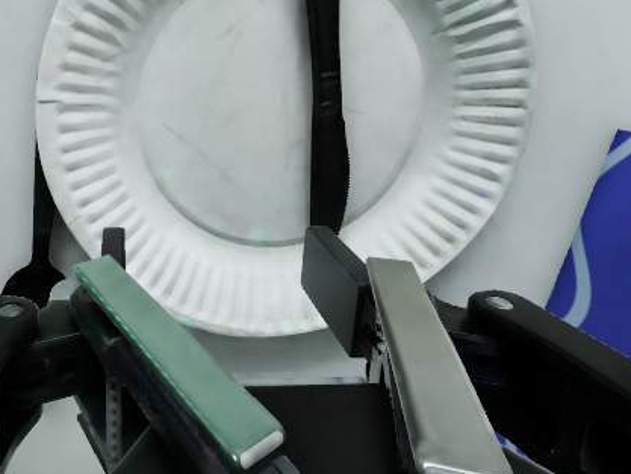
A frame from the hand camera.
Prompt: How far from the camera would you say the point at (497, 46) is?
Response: 25.7 centimetres.

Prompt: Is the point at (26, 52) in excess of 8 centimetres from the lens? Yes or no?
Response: Yes.

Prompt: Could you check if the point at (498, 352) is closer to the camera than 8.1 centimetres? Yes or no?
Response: No.

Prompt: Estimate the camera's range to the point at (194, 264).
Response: 25.5 centimetres.

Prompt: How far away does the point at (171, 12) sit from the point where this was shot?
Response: 20.8 centimetres.

